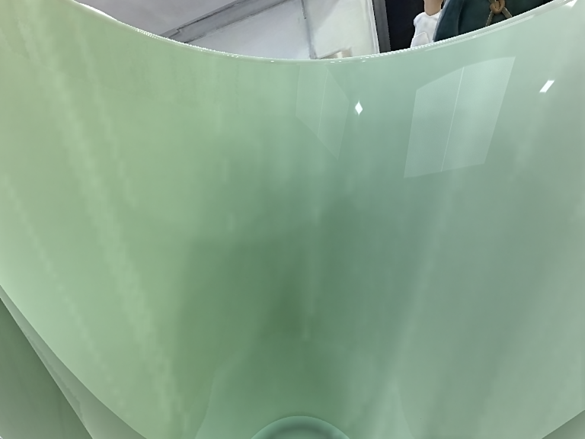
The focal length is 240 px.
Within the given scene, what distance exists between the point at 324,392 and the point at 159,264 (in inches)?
3.78

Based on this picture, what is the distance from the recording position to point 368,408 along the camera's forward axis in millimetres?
95

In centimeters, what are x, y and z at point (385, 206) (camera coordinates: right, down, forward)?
(2.9, -0.4, 7.6)

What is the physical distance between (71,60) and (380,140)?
2.82 inches

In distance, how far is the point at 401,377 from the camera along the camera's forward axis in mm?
79

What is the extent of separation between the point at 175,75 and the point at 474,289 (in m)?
0.087

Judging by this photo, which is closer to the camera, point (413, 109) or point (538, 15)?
point (538, 15)

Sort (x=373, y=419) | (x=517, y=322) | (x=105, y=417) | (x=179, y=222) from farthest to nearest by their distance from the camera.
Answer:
(x=373, y=419)
(x=179, y=222)
(x=517, y=322)
(x=105, y=417)

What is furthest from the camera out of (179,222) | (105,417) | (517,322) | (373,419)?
(373,419)

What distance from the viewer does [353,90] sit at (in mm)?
73

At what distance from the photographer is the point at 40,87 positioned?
34 mm

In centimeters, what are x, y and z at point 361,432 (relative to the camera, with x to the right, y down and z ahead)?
(2.9, 9.0, 10.0)

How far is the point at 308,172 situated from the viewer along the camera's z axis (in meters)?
0.082

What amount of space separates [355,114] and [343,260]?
0.163ft

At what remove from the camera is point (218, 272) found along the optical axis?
0.258ft

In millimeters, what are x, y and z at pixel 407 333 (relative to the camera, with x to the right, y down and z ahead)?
(36, 36, 75)

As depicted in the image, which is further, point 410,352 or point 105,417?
point 410,352

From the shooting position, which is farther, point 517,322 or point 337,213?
point 337,213

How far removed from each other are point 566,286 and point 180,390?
86 millimetres

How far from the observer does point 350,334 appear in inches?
3.71

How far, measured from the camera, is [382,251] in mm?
79

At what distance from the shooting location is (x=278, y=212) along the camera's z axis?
0.280 ft

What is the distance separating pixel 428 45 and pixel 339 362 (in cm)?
11.3
